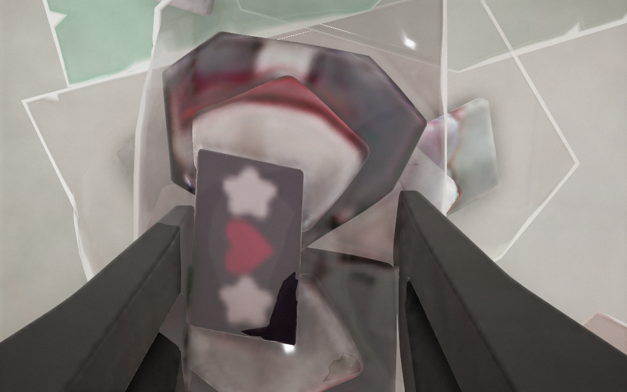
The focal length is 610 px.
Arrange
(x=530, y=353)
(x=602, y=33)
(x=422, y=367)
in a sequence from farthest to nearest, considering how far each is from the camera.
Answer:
(x=602, y=33), (x=422, y=367), (x=530, y=353)

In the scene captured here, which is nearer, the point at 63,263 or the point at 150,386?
the point at 150,386

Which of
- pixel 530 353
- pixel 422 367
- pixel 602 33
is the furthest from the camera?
pixel 602 33

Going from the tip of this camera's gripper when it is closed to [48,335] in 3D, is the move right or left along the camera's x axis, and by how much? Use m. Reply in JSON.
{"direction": "left", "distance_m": 0.024}

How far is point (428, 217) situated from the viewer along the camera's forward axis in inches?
3.36

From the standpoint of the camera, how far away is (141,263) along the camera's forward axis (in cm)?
7.8

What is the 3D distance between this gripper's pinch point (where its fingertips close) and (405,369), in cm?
2.9

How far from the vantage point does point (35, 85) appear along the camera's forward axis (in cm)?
15.5

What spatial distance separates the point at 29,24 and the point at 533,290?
144 mm

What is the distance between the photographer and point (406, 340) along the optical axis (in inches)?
3.64

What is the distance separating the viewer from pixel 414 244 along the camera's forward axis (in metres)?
0.084

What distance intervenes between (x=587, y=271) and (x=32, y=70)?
0.149 metres

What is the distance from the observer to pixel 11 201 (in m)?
0.156

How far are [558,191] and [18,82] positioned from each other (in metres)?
0.139

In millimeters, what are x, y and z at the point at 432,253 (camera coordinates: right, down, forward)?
(14, 7, 74)

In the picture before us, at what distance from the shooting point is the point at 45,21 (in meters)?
0.155

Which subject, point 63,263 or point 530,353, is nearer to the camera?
point 530,353

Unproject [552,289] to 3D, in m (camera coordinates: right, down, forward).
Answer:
(0.060, 0.023, 0.154)

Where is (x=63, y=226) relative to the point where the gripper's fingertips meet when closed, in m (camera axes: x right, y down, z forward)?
(-0.060, 0.003, 0.052)

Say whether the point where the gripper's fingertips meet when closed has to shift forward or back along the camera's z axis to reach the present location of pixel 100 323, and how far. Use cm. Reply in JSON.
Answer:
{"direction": "back", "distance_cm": 4.1}

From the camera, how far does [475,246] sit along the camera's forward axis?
0.249ft

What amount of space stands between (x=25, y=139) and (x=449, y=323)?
128 mm

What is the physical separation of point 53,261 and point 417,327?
0.343 feet

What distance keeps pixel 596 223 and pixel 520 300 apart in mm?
104

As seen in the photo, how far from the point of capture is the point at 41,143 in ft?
0.511

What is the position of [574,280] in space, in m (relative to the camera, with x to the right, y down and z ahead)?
(0.065, 0.021, 0.154)
